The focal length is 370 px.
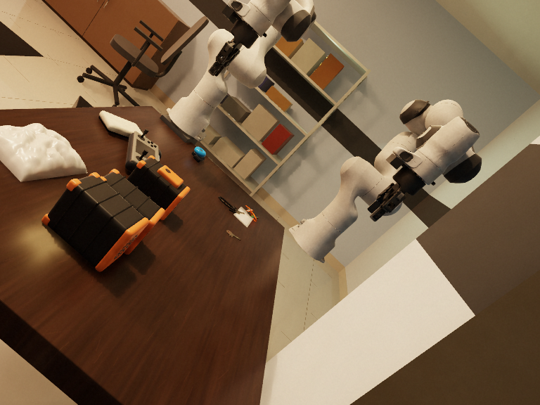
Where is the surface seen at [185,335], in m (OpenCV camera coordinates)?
(-0.145, 0.227, 0.625)

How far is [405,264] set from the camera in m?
0.705

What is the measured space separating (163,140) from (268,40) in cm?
57.5

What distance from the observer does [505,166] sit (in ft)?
2.295

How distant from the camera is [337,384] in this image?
1.835 ft

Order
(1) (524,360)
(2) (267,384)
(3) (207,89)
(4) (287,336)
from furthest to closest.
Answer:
(4) (287,336), (3) (207,89), (2) (267,384), (1) (524,360)

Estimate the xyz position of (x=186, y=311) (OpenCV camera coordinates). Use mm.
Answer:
(-154, 202, 672)

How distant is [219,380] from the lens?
60.6 cm

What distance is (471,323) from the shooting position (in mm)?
426

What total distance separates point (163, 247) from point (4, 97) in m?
2.027

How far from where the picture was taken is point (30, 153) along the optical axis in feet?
2.031

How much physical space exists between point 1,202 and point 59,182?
14.3 centimetres

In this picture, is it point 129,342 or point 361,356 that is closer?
point 129,342

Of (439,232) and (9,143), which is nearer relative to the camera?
(9,143)

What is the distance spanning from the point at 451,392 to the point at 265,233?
0.970 m

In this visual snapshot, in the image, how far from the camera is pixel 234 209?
1246 millimetres

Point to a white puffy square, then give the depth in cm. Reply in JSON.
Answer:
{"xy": [45, 159], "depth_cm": 64.0}

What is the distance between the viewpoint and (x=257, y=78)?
53.93 inches
